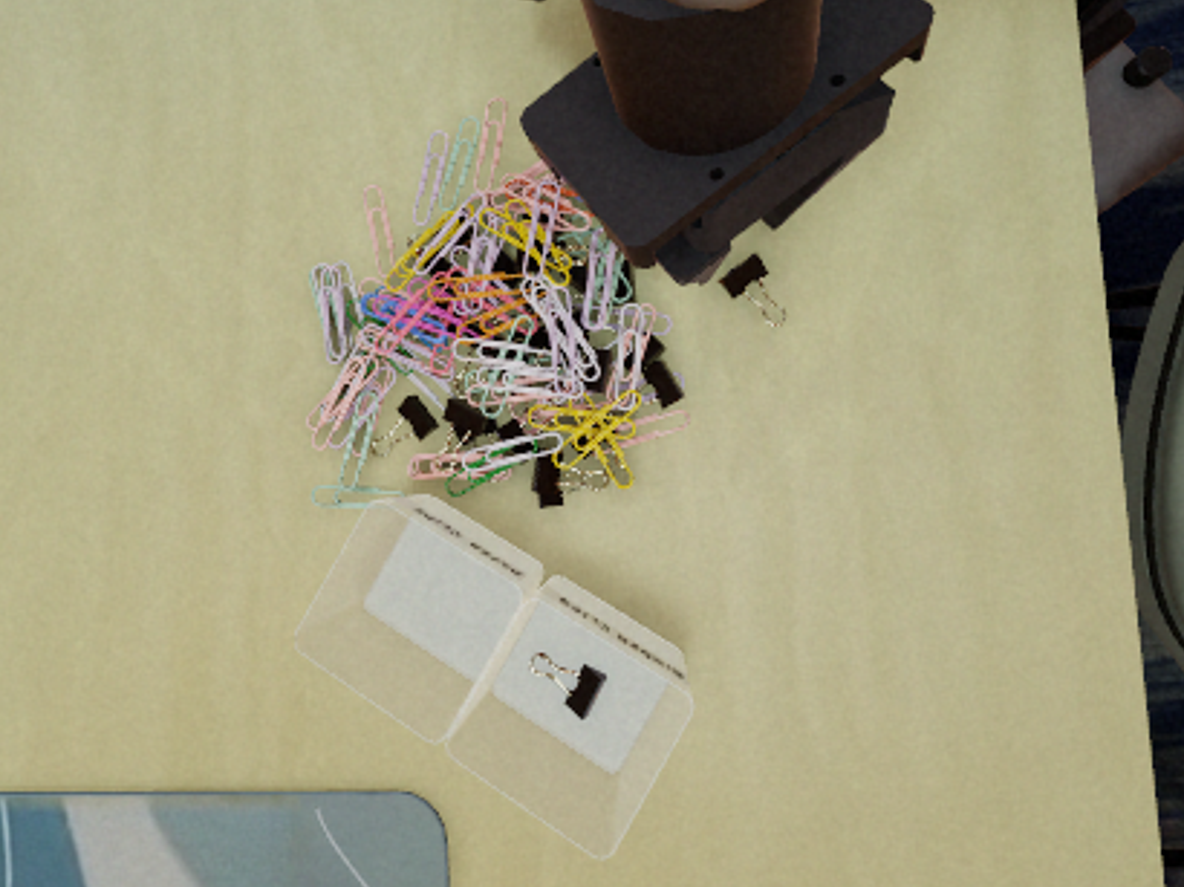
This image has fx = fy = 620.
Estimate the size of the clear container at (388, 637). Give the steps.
Real size ≈ 15.4 cm
Edge pixels: (333, 563), (660, 768)
Size in the image = sqrt((660 - 333)^2 + (768 - 563)^2) = 386 px
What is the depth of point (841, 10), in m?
0.17
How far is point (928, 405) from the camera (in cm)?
27.6
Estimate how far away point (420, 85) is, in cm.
32.0
